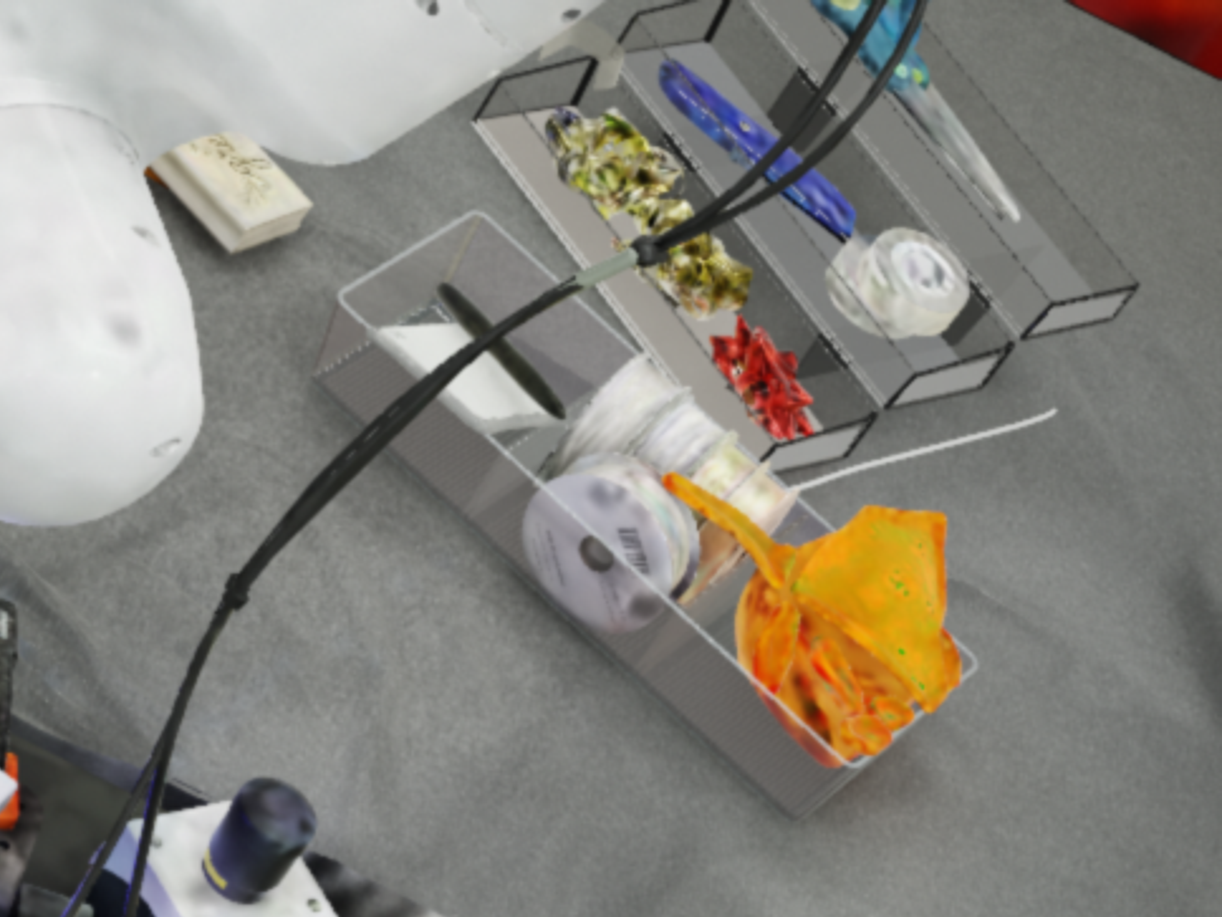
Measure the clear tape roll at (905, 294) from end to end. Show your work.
Actual size: about 5.5 cm
Edge pixels: (868, 248), (956, 314)
Size in pixels = sqrt((956 - 868)^2 + (314 - 248)^2) = 110 px
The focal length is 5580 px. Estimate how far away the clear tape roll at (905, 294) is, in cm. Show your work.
Distance = focal length * actual size / size in pixels = 5580 * 5.5 / 110 = 279.0 cm
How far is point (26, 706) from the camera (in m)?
2.42
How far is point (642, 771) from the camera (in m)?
2.58
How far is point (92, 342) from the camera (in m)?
1.91
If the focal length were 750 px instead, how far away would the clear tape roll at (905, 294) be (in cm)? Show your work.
Distance = focal length * actual size / size in pixels = 750 * 5.5 / 110 = 37.5 cm
